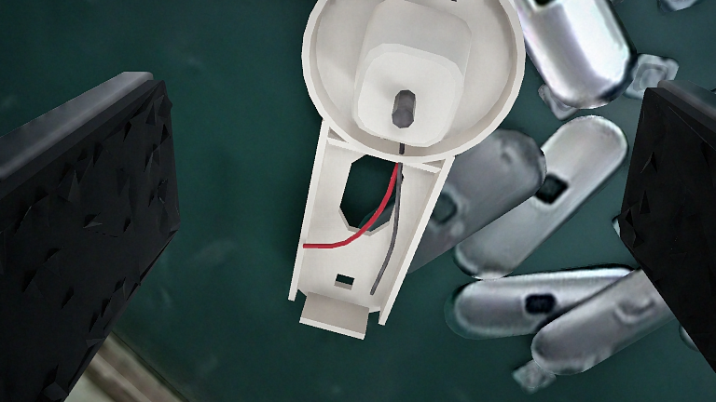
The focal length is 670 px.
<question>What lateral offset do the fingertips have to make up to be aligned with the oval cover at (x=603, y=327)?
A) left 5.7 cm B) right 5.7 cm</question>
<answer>B) right 5.7 cm</answer>
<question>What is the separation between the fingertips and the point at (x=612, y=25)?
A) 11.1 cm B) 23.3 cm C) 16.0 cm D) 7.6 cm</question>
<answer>D) 7.6 cm</answer>
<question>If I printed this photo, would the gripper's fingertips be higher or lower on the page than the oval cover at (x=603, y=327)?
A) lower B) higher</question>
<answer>B) higher</answer>
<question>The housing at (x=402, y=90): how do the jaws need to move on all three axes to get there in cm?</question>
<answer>Right 0.1 cm, up 0.3 cm, forward 2.6 cm</answer>
